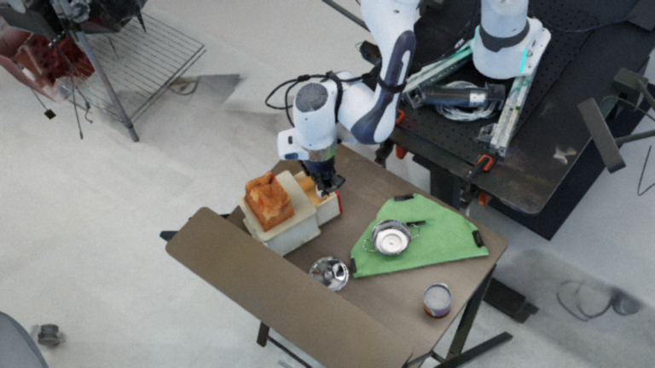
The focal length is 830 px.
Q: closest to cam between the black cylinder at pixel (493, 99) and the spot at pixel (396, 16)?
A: The spot at pixel (396, 16) sits closer.
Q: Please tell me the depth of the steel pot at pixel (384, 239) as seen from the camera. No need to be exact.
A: Roughly 2.1 meters from the viewpoint.
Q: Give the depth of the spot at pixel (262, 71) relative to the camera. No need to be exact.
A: That's 3.4 meters.
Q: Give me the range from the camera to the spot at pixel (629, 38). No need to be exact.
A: Estimated at 2.2 meters.
